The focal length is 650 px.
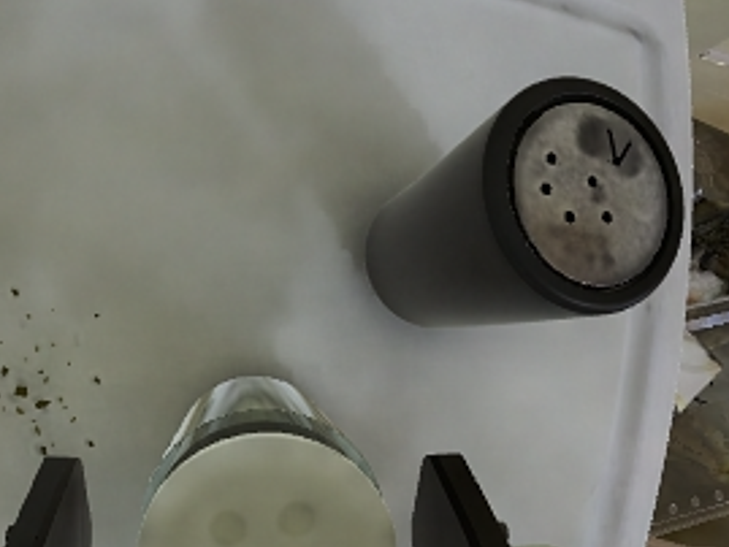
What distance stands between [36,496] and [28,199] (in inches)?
4.14

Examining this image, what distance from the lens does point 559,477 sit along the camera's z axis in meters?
0.191

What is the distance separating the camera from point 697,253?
39.7 centimetres

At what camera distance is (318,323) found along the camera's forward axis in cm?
18.0

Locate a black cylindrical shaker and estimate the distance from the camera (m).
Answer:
(597, 239), 0.097 m

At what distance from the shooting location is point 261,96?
183 mm

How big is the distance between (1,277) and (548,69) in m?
0.181

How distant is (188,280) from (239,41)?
73 mm

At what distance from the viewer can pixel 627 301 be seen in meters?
0.096

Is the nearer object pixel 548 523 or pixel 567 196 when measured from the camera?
pixel 567 196

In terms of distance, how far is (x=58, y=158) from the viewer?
0.558 ft

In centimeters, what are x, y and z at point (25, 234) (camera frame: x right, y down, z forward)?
(-9.5, -1.3, 16.6)

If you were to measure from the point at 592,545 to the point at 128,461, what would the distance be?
0.150 meters

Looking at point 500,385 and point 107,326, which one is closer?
point 107,326

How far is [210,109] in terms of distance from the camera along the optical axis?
0.589 ft

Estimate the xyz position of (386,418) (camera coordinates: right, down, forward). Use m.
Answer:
(0.007, 0.041, 0.182)

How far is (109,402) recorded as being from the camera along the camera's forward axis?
16.7 centimetres

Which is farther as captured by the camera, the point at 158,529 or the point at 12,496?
the point at 12,496
